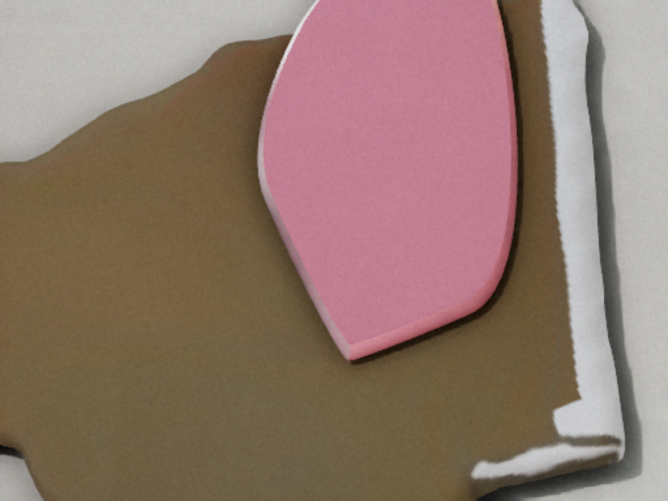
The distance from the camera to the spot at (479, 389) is 26.1 inches.
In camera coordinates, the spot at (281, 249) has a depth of 27.3 inches.
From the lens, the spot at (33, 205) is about 28.0 inches away.
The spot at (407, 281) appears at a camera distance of 26.6 inches.
